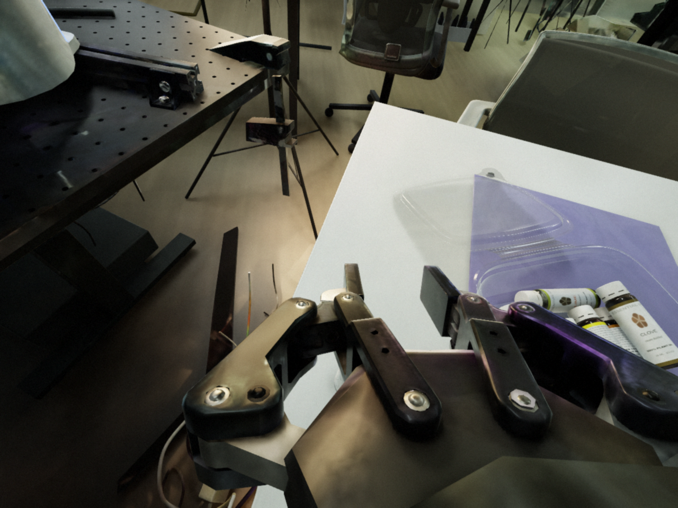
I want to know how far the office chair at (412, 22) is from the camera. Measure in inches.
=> 45.3 inches or so.
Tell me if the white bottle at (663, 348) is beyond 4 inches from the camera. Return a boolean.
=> true
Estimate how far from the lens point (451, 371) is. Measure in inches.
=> The camera is 3.4 inches from point (451, 371).
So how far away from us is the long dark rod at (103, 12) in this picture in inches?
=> Its depth is about 18.2 inches.
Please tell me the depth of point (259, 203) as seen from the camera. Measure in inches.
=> 52.9 inches.
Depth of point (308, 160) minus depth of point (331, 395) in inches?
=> Point (308, 160) is farther by 51.7 inches.
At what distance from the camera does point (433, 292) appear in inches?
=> 5.9 inches from the camera.
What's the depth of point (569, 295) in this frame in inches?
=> Looks like 11.5 inches.
